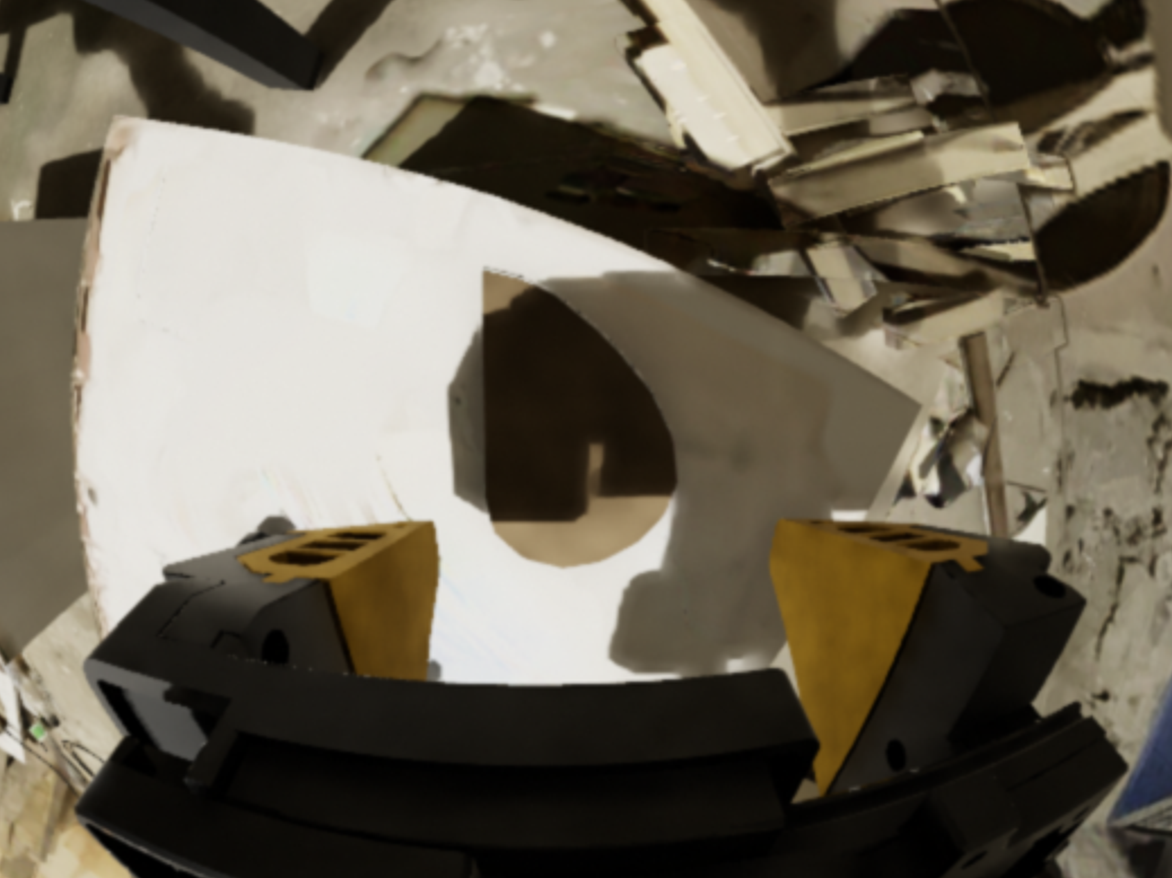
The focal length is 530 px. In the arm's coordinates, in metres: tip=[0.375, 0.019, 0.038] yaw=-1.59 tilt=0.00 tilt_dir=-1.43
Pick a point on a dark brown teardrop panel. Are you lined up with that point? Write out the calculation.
Dark brown teardrop panel: at (572, 472)
Going straight down, the gripper lands at: (599, 492)
Error right in the image ≈ -0.008 m
Error up in the image ≈ 0.006 m
Image right, in the arm's axes = (cos(yaw), sin(yaw)) = (cos(-1.59), sin(-1.59)) = (-0.019, -1.000)
Image up, in the arm's axes = (-sin(yaw), cos(yaw)) = (1.000, -0.019)
Move = error right * image right + error up * image up = -0.008 * (-0.019, -1.000) + 0.006 * (1.000, -0.019) = (0.006, 0.008) m
New position = tip + move = (0.375, 0.019) + (0.006, 0.008) = (0.381, 0.027) m
Distance to move = sqrt(0.006^2 + 0.008^2) = 0.010 m
Lined up (within 0.02 m)? 0.010 < 0.02, so yes
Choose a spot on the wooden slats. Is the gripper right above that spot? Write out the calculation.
Wooden slats: at (678, 50)
Going straight down, the gripper lands at: (599, 492)
Error right in the image ≈ 0.076 m
Error up in the image ≈ 0.233 m
Image right, in the arm's axes = (cos(yaw), sin(yaw)) = (cos(-1.59), sin(-1.59)) = (-0.019, -1.000)
Image up, in the arm's axes = (-sin(yaw), cos(yaw)) = (1.000, -0.019)
Move = error right * image right + error up * image up = 0.076 * (-0.019, -1.000) + 0.233 * (1.000, -0.019) = (0.232, -0.080) m
New position = tip + move = (0.375, 0.019) + (0.232, -0.080) = (0.607, -0.061) m
Distance to move = sqrt(0.232^2 + (-0.080)^2) = 0.245 m
Lined up (within 0.02 m)? 0.245 >= 0.02, so no
